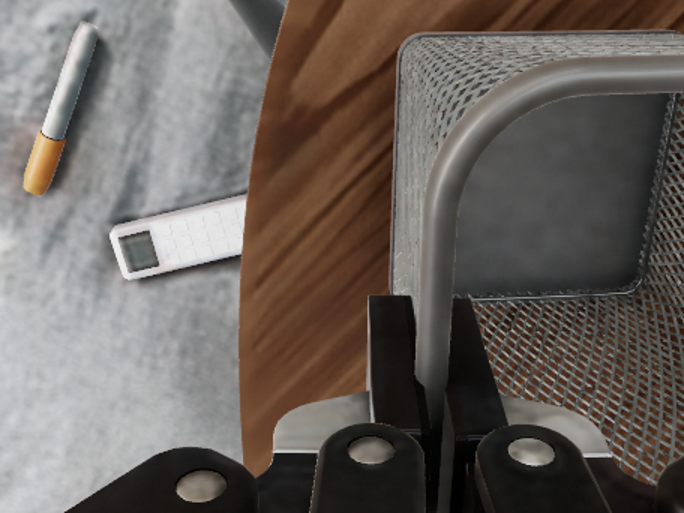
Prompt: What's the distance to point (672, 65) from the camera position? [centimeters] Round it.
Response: It's 10 cm away.

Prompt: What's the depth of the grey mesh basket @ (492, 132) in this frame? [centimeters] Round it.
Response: 10 cm, roughly.

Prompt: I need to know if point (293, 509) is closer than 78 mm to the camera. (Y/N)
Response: N

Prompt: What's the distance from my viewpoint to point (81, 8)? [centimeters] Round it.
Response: Its depth is about 67 cm.

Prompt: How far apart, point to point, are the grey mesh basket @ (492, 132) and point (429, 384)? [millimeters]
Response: About 33 mm, straight-line.

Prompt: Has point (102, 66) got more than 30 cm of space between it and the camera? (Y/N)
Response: Y

